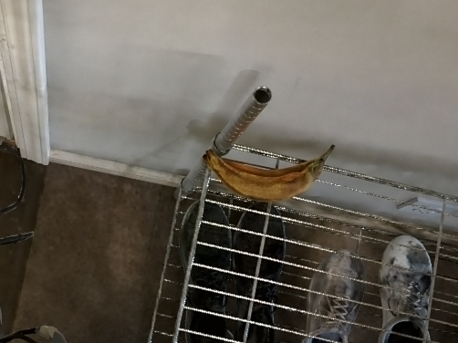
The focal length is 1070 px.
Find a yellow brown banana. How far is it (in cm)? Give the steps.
Location: (261, 193)
Opposite edges: (215, 173), (312, 181)
Span in pixels = sqrt((312 - 215)**2 + (181 - 173)**2) = 97 px
Actual span ~ 13.2 cm
Depth = focal length * actual span / span in pixels = 1070 * 13.2 / 97 = 145.6 cm
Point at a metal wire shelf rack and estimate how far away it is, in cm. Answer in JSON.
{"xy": [192, 179], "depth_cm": 180.6}
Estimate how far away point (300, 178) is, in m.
1.448
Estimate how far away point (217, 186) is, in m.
2.018
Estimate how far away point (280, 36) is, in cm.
112.8
